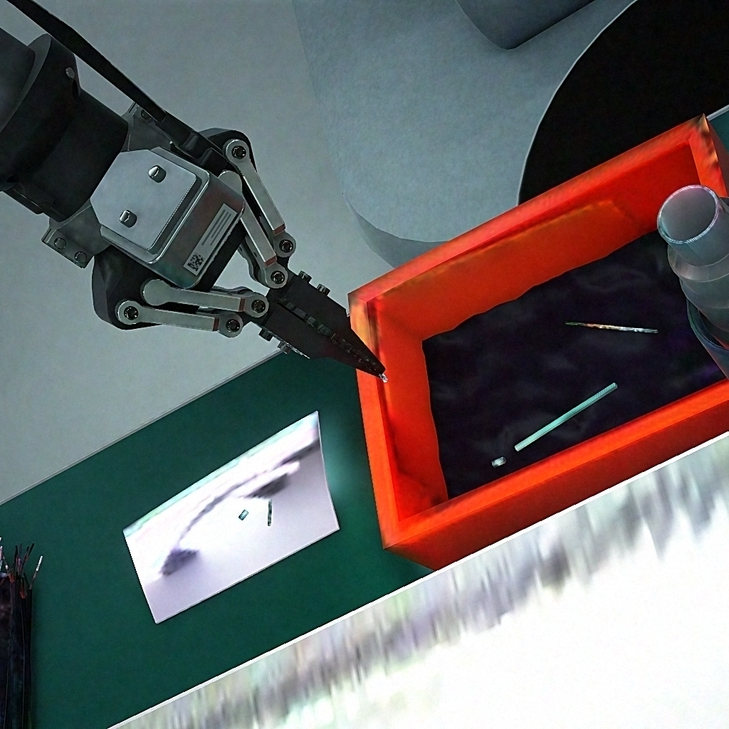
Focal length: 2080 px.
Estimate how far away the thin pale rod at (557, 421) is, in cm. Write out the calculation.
Real size ≈ 5.3 cm
Opposite edges: (515, 449), (616, 384)
Size in pixels = √((616 − 515)² + (449 − 384)²) = 120 px
Depth = focal length × real size / size in pixels = 2080 × 5.3 / 120 = 91.9 cm
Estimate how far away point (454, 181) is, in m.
1.67
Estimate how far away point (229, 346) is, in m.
2.12
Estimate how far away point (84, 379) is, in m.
2.21
